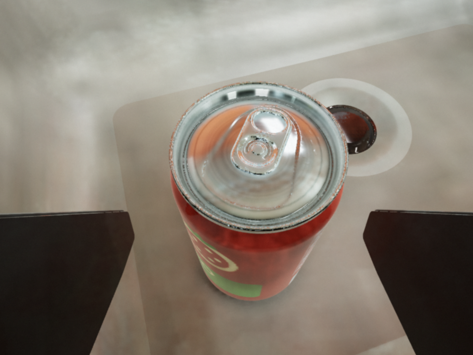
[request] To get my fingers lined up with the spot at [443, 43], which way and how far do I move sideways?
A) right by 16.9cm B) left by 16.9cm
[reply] A) right by 16.9cm
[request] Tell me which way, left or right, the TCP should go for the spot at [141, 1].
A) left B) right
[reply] A) left
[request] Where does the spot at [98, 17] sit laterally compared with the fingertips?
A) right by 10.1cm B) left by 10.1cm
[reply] B) left by 10.1cm
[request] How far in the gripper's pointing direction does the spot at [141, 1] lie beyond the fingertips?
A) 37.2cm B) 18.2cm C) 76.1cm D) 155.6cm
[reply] B) 18.2cm
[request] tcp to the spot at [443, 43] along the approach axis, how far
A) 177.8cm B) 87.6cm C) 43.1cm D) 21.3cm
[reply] D) 21.3cm
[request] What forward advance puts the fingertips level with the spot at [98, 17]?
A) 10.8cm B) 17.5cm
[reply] B) 17.5cm
